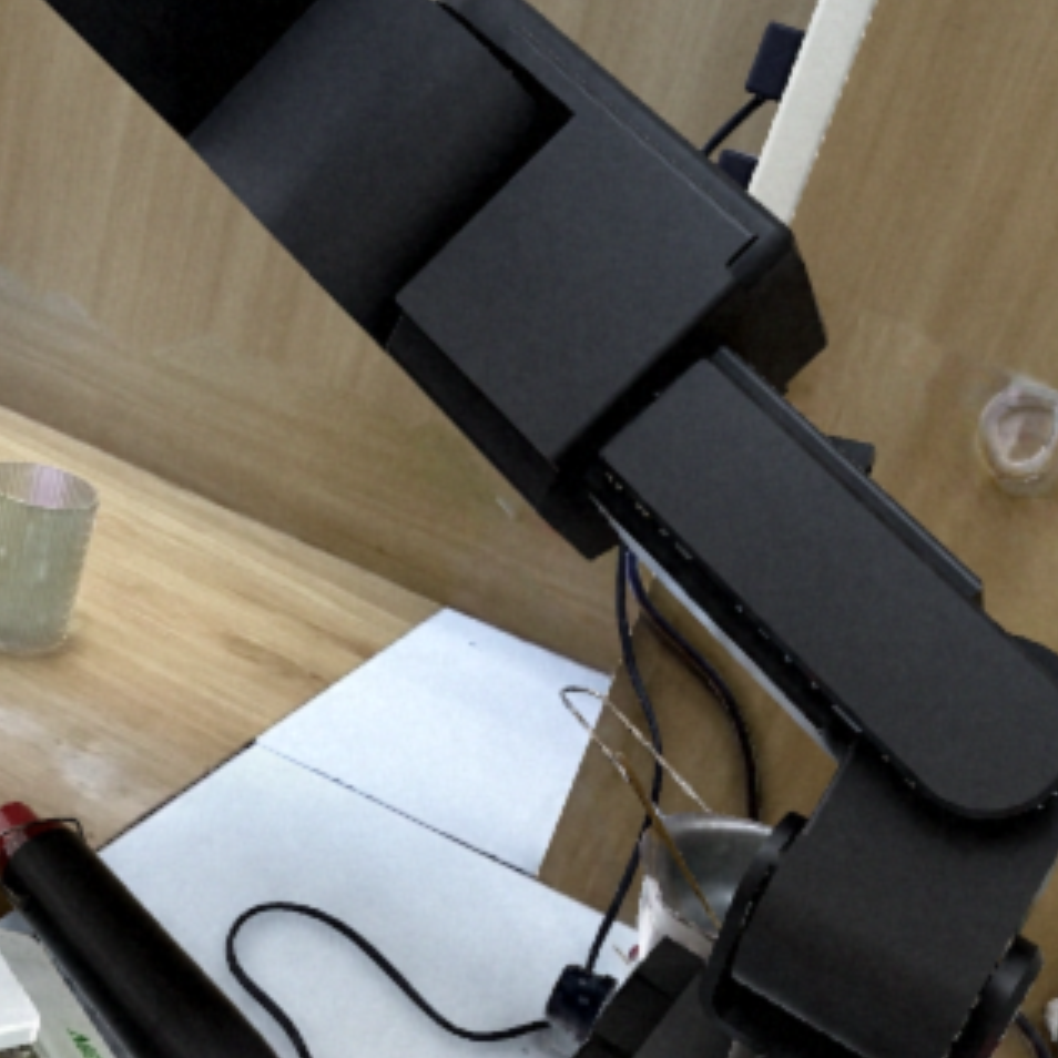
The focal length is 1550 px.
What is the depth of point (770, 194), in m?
0.72
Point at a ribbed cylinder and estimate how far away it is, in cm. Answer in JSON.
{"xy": [21, 590], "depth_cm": 88.7}
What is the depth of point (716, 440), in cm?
42.2
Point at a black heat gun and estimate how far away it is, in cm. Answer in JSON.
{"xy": [121, 933], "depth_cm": 63.3}
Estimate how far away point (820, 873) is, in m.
0.40
